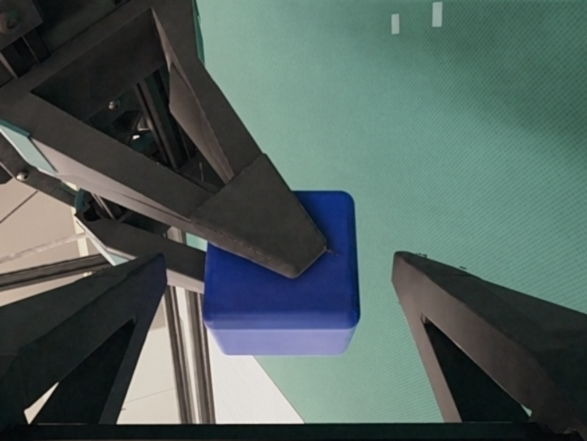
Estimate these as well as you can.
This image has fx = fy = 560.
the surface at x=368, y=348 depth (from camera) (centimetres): 32.0
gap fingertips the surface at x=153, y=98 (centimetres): 6.6
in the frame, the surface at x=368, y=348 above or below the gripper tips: below
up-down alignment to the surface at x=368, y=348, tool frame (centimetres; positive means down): 12.6
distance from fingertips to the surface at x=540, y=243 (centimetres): 9.2
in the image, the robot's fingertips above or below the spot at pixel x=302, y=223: below
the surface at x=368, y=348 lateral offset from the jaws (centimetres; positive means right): 4.8
